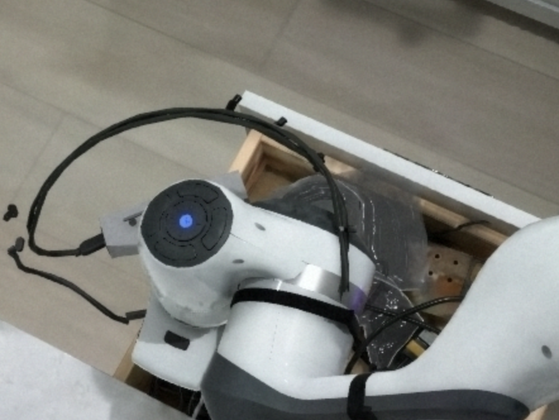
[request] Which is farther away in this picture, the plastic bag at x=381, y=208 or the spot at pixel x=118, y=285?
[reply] spot at pixel x=118, y=285
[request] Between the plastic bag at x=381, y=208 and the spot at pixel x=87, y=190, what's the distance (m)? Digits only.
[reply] 1.07
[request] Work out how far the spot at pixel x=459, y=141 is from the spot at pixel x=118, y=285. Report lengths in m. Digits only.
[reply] 0.69
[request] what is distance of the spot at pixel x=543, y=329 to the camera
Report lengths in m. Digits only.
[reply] 0.70
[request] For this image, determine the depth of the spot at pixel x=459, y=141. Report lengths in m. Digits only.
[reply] 2.21
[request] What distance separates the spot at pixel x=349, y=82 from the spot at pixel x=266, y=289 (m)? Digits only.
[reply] 1.44
